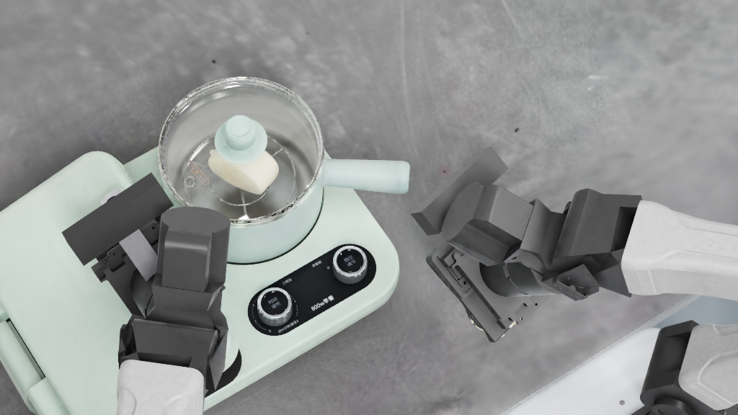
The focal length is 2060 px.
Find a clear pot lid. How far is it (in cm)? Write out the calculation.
Position in the image: (229, 130)
Opposite edges: (165, 119), (317, 176)
Size in the image = √((317 − 165)² + (176 − 119)²) = 162 px
Real size ≈ 15.6 cm
Depth = focal length × real size / size in the image = 2060 × 15.6 / 162 = 198.4 cm
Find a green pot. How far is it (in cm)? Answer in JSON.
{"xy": [341, 171], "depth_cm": 196.3}
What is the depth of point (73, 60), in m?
2.156
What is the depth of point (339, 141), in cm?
211.6
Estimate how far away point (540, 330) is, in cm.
202.3
